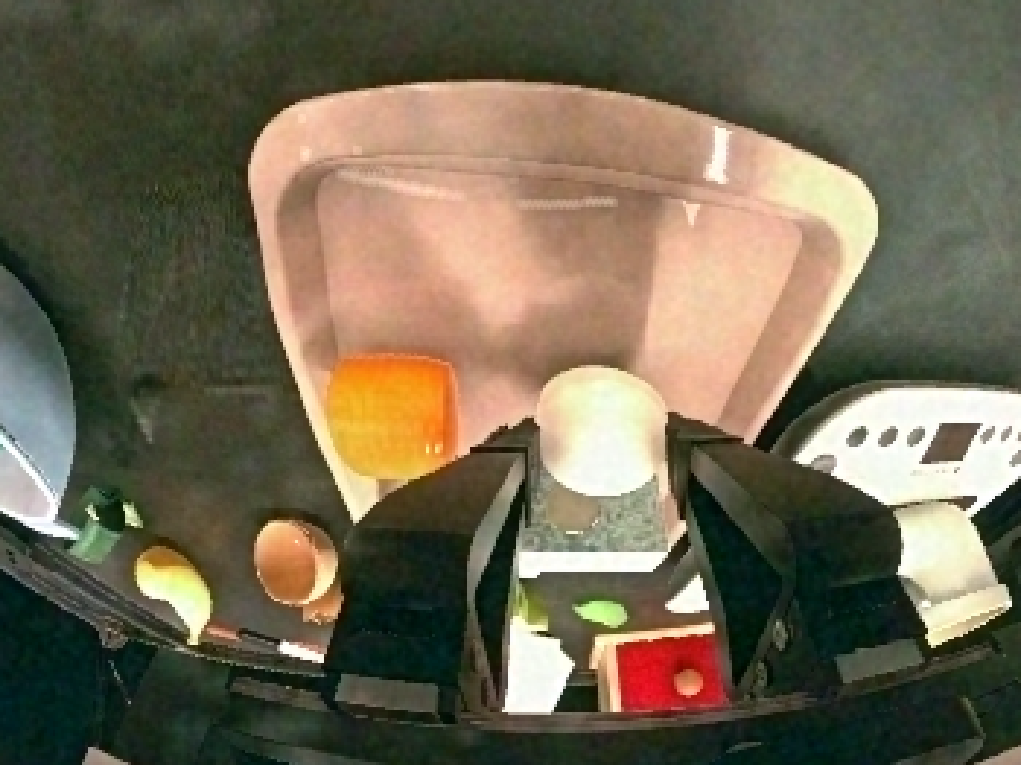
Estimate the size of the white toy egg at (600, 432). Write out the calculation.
Actual size ≈ 3.3 cm
Edge pixels: (600, 368), (600, 496)
Apparent size = 496 - 368 = 128 px
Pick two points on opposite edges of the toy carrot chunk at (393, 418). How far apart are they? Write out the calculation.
Actual size ≈ 3.3 cm
Edge pixels: (393, 353), (393, 478)
Apparent size = 478 - 353 = 125 px
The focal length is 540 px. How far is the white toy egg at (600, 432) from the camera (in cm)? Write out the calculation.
Depth = focal length * actual size / apparent size = 540 * 3.3 / 128 = 13.9 cm
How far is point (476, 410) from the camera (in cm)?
17.1
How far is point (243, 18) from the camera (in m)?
0.08
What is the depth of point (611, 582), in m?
0.33
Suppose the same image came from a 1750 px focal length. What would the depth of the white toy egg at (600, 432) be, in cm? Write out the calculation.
Depth = focal length * actual size / apparent size = 1750 * 3.3 / 128 = 45.1 cm
